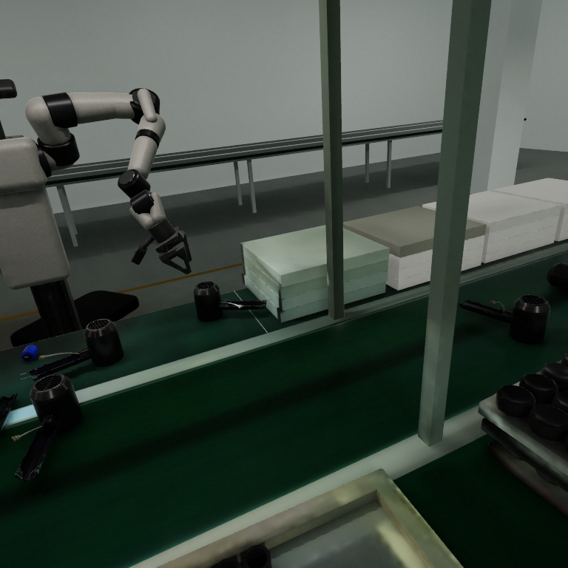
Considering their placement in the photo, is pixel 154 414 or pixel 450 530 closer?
pixel 450 530

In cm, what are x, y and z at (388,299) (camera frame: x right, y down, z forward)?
(30.7, 4.7, 123.1)

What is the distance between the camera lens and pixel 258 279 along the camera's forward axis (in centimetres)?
127.4

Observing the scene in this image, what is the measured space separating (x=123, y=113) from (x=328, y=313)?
0.808 m

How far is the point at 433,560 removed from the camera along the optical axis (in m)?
0.524

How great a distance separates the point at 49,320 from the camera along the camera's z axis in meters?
1.415

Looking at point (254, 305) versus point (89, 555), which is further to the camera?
point (254, 305)

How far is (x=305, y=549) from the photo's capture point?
0.568 metres

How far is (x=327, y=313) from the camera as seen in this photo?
1.185m

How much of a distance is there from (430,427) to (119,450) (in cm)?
55.8

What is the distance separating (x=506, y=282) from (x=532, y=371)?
468 millimetres

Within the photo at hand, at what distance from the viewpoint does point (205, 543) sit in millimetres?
594

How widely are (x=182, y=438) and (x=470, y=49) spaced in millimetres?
757

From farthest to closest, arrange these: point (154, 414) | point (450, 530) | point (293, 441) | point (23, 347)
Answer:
point (23, 347)
point (154, 414)
point (293, 441)
point (450, 530)

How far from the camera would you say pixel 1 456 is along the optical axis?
78.0 cm

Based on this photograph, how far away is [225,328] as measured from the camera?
114.6 cm

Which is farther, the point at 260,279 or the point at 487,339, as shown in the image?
the point at 260,279

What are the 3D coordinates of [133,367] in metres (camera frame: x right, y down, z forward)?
(-0.361, 0.202, 1.006)

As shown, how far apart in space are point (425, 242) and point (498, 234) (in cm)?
32.8

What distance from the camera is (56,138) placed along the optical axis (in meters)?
1.132

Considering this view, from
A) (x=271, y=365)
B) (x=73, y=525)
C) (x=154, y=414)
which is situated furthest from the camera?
(x=271, y=365)

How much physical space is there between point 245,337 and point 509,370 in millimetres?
619

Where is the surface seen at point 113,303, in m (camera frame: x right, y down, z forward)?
(-0.818, 0.094, 2.011)
